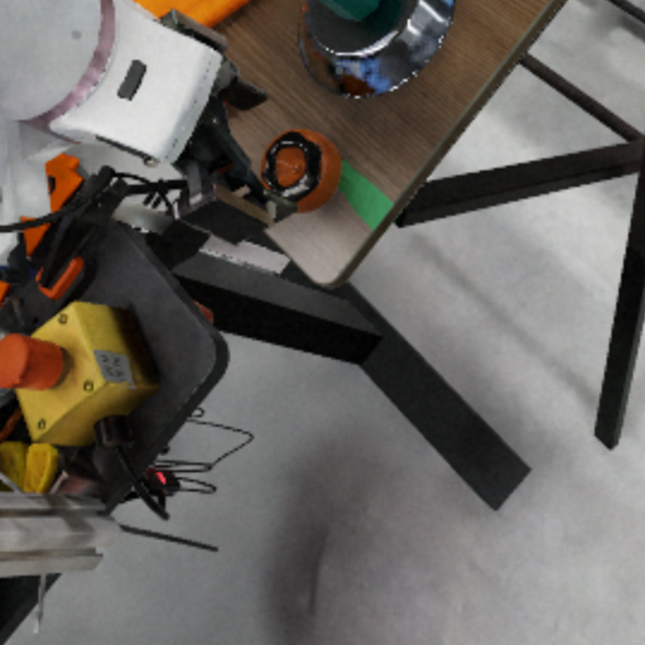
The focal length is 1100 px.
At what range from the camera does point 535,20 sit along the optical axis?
0.72 m

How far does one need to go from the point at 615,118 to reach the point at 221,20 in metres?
0.41

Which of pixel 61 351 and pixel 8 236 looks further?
pixel 61 351

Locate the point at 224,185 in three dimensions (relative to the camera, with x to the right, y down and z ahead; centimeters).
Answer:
(-5.9, -8.2, 65.6)

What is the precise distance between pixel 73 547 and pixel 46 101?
36.4cm

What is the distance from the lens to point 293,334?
135.0 centimetres

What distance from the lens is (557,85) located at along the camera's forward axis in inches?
42.36

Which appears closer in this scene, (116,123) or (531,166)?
(116,123)

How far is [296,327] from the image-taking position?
134.3cm

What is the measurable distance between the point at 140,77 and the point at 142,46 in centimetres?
1.7

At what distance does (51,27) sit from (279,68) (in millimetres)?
320

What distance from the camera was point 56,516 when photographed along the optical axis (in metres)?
0.81

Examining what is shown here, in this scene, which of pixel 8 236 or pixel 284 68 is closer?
pixel 8 236

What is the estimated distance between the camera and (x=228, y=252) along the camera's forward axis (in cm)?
99.4

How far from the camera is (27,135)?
63.9 centimetres

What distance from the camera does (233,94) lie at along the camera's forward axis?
749mm

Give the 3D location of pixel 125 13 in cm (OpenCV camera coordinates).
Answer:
(-10.2, -16.0, 56.2)
